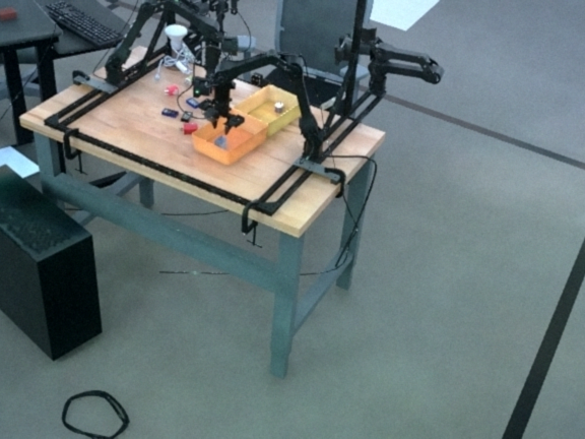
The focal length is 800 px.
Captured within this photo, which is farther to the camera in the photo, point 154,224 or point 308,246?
point 308,246

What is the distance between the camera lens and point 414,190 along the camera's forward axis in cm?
437.9

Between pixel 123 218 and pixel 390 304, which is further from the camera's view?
pixel 390 304

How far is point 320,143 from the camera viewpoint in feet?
9.662

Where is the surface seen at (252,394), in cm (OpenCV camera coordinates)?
(-16.0, 69.9, 322.1)

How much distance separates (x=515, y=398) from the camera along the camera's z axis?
3.300 meters

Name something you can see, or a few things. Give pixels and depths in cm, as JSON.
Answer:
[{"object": "computer", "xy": [40, 243], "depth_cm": 298.7}]

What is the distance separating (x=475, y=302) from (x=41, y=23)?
2288 millimetres

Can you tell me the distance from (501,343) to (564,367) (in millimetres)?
283

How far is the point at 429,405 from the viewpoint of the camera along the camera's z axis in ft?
10.630

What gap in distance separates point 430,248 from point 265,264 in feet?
4.260

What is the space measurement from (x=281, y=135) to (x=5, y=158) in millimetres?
1701

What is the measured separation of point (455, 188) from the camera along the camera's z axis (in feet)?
14.513

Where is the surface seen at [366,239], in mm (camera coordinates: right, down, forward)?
(369, 99, 4025)

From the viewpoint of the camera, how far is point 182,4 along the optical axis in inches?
122.83

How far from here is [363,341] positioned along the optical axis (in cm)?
348.5

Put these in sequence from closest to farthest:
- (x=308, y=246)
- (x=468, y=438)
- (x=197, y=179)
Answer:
(x=197, y=179), (x=468, y=438), (x=308, y=246)

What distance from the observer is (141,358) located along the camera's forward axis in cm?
332.6
